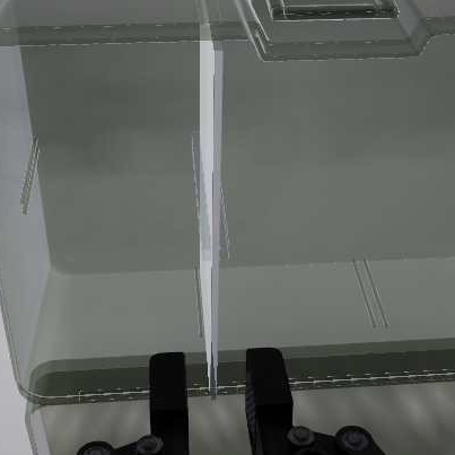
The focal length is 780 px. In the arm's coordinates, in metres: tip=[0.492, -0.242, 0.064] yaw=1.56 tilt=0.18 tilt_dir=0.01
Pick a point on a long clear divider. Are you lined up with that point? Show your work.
Long clear divider: pixel (212, 165)
Spot straight below the gripper: (197, 193)
Gap right in the picture ≈ 0.001 m
Gap up in the picture ≈ 0.046 m
Picture right, in the arm's axes = (cos(yaw), sin(yaw)) = (cos(1.56), sin(1.56)) = (0.011, 1.000)
Picture up, in the arm's axes = (-sin(yaw), cos(yaw)) = (-1.000, 0.011)
Move = gap right × picture right + gap up × picture up = 0.001 × (0.011, 1.000) + 0.046 × (-1.000, 0.011) = (-0.046, 0.002) m
Goal = tip + move = (0.492, -0.242) + (-0.046, 0.002) = (0.446, -0.240) m
Distance to move = √((-0.046)² + 0.002²) = 0.046 m
Lined up (within 0.02 m)? 0.046 ≥ 0.02, so no
